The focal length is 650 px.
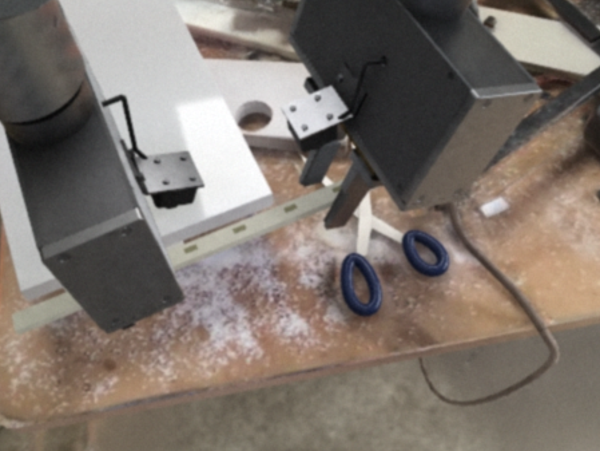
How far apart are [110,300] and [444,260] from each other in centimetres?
30.5

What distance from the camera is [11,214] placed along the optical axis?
480mm

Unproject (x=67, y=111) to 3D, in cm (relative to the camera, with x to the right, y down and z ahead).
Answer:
(-9.9, -4.8, 26.9)

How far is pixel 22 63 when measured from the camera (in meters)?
0.23

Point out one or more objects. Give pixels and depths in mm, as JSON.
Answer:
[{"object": "off-white trim strip", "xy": [270, 218], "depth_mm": 445}]

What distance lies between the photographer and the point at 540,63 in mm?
610

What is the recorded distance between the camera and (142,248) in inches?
10.73

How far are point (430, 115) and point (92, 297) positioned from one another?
184mm

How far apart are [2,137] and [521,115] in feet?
1.32

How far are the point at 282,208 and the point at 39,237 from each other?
0.711 feet

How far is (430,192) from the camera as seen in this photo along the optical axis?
1.157 feet

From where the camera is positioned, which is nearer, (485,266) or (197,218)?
(197,218)

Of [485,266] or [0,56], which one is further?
[485,266]

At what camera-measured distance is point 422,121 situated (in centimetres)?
33.0

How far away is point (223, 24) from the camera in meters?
0.67

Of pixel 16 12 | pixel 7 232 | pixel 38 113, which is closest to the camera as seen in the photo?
pixel 16 12

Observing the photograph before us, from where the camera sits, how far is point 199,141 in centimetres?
51.6

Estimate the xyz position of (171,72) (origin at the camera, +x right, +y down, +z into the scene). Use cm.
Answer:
(-11.1, -13.2, 55.4)
